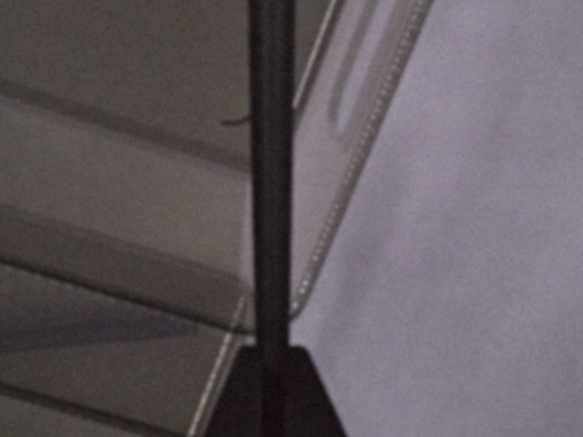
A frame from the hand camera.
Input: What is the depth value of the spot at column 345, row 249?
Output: 23.5 centimeters
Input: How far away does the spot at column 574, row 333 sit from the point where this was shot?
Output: 24.8 centimeters
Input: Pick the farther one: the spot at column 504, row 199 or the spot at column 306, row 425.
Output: the spot at column 504, row 199
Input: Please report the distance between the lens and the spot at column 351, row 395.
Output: 25.7 centimeters
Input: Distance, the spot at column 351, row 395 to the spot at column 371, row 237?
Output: 5.5 centimeters
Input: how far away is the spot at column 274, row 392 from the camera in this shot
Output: 12.3 centimeters
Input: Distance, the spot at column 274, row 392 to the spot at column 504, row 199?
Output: 12.7 centimeters
